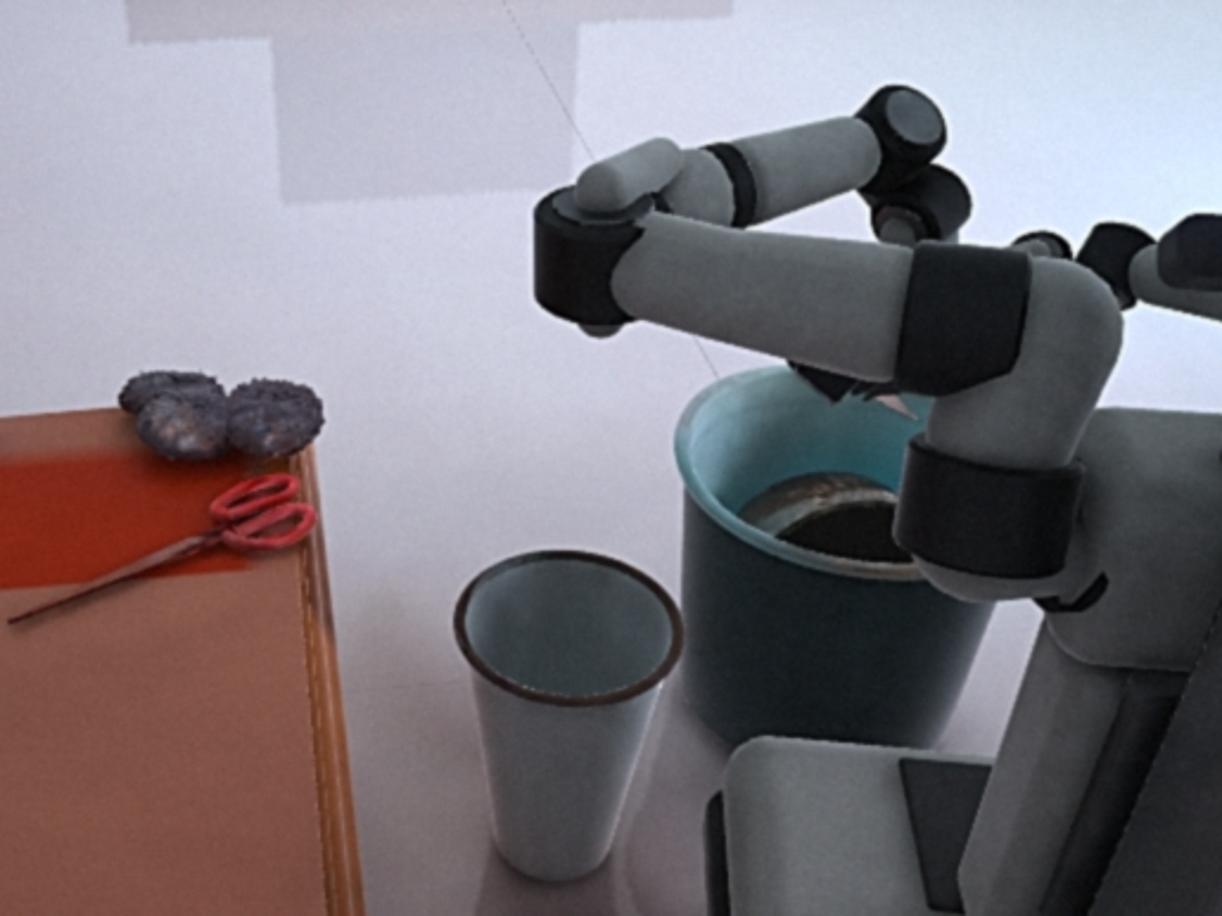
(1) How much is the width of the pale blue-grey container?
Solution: Around 16.2 centimetres
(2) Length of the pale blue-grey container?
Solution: Around 27.9 centimetres
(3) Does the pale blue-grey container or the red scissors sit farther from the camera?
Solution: The pale blue-grey container
